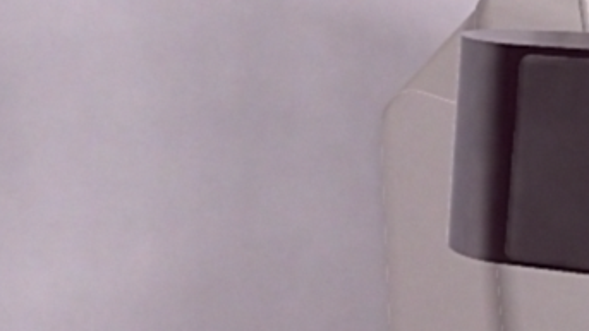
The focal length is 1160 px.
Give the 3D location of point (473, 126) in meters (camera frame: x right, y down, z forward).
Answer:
(0.023, -0.005, 0.150)

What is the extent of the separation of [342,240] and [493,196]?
159mm

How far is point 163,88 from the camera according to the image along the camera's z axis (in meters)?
0.296

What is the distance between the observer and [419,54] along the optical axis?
352 mm

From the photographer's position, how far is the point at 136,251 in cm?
27.3

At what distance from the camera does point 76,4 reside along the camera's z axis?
11.50 inches

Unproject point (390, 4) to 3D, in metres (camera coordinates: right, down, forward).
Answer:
(0.029, -0.049, 0.354)

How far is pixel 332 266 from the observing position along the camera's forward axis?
0.302 m

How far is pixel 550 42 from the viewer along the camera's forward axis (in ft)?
0.485

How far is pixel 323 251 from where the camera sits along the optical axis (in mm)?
303

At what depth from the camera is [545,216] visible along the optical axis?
0.146 metres

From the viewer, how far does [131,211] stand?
27.7cm

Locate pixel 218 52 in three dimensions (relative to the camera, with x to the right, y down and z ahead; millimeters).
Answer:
(-20, -30, 311)

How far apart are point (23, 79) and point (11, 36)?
12mm
